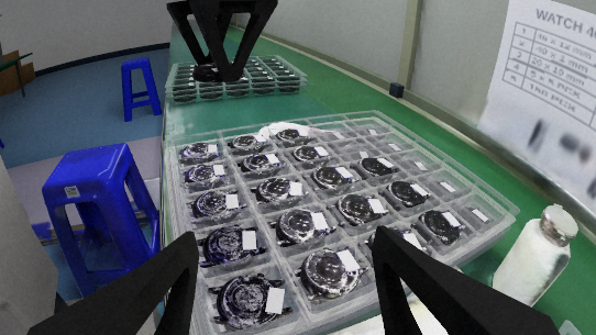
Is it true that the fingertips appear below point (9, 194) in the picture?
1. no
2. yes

2

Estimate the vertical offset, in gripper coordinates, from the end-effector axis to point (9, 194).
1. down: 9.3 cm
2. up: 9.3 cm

1

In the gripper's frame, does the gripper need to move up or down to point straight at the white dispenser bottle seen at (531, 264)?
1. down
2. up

1

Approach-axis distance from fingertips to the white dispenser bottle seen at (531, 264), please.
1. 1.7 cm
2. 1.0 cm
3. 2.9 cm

3

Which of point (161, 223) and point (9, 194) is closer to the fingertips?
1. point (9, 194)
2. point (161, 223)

2

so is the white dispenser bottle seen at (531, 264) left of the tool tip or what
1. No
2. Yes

1

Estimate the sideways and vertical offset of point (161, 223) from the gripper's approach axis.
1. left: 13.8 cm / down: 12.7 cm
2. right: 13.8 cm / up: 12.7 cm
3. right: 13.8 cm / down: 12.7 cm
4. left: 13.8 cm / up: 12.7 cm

1

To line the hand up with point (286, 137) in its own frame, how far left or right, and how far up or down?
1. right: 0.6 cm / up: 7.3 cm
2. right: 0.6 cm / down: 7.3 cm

2

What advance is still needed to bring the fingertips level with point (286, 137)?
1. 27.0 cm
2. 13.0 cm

1

